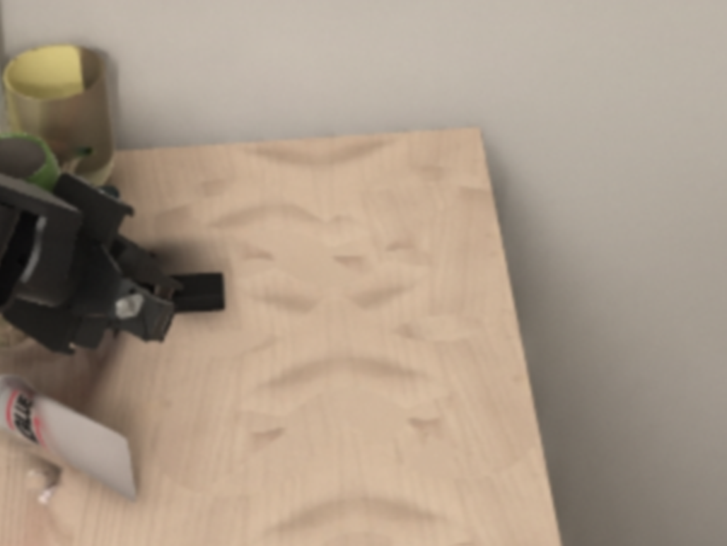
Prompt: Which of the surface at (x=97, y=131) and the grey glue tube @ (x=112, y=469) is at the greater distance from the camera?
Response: the surface at (x=97, y=131)

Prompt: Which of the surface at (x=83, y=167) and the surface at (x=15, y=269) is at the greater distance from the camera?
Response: the surface at (x=83, y=167)

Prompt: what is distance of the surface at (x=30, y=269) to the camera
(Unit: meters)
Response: 1.29 meters

